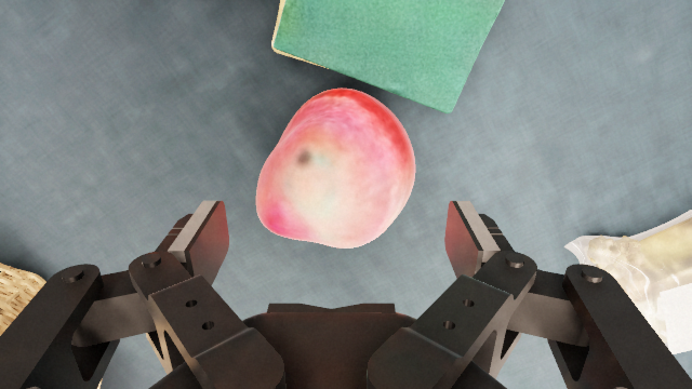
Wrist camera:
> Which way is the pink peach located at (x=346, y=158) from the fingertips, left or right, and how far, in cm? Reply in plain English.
The off-center distance of the pink peach located at (x=346, y=158) from the gripper centerline is 0.4 centimeters right.
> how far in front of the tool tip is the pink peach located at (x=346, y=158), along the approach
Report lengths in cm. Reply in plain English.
For the fingertips to be even with the pink peach located at (x=346, y=158), the arm must advance 1.8 centimeters.
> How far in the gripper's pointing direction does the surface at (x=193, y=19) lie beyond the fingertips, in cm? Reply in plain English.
Along where the gripper points, the separation between its tips and the surface at (x=193, y=19) is 9.1 centimeters.
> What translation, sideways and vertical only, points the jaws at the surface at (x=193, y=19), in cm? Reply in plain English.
Relative to where the gripper currently aims, the surface at (x=193, y=19) lies 7.7 centimeters left and 6.8 centimeters up.
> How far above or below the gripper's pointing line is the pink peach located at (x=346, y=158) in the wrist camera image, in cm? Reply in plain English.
In the end effector's frame, the pink peach located at (x=346, y=158)'s up/down displacement from the approach line is 1.7 centimeters up.
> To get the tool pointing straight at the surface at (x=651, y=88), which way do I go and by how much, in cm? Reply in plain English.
In the plane at right angles to the fingers, the tool must move to align with the surface at (x=651, y=88) by 17.6 centimeters right and 3.3 centimeters up.
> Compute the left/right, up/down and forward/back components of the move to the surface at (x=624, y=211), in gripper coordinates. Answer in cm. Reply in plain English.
Measured from the fingertips in gripper coordinates, the surface at (x=624, y=211) lies 18.3 centimeters right, 4.5 centimeters down and 9.0 centimeters forward.
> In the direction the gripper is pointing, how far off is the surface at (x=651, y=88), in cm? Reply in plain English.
Counting only the direction the gripper points, the surface at (x=651, y=88) is ahead of the jaw tips by 9.1 centimeters.
